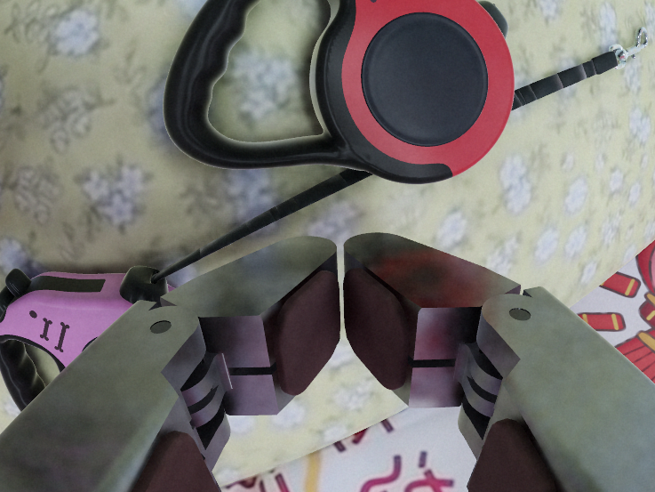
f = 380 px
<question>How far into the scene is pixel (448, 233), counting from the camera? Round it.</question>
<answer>19 cm</answer>
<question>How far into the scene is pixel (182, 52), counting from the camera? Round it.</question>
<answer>10 cm</answer>
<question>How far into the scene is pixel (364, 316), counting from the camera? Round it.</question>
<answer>10 cm</answer>
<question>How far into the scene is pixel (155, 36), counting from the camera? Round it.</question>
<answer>12 cm</answer>
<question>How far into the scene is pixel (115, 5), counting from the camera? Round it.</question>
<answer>11 cm</answer>
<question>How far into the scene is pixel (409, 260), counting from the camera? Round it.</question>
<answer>10 cm</answer>
